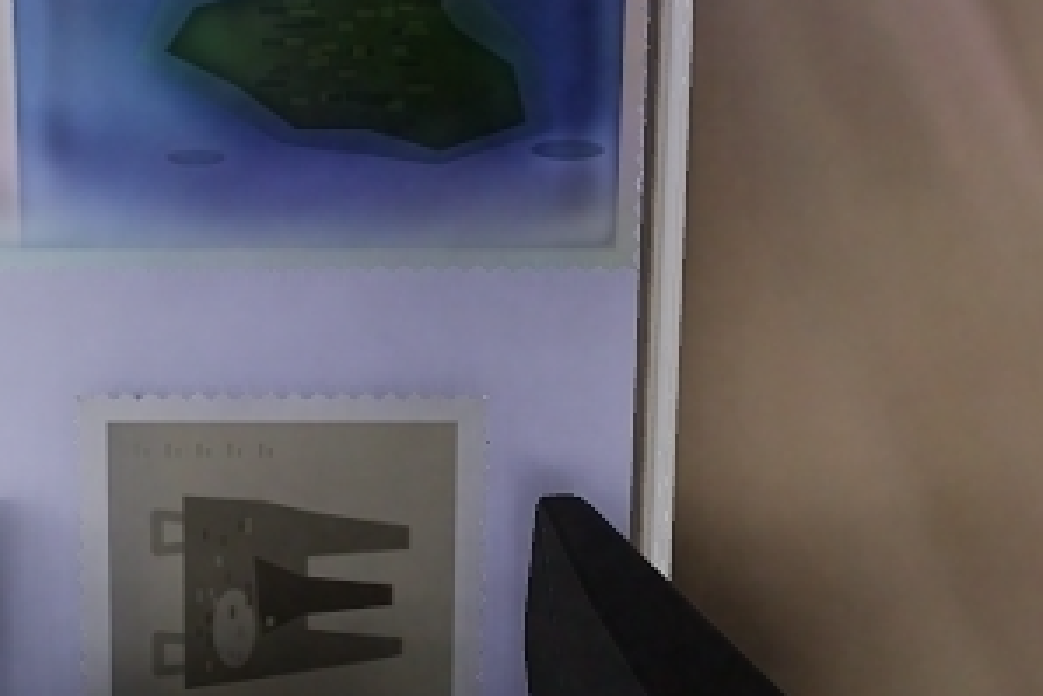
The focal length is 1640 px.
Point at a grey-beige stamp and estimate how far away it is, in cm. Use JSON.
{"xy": [358, 603], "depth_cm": 12.0}
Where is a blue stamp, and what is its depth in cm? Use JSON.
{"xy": [131, 68], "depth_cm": 11.4}
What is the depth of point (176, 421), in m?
0.117
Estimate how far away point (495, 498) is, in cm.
12.0
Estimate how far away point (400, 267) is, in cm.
11.8
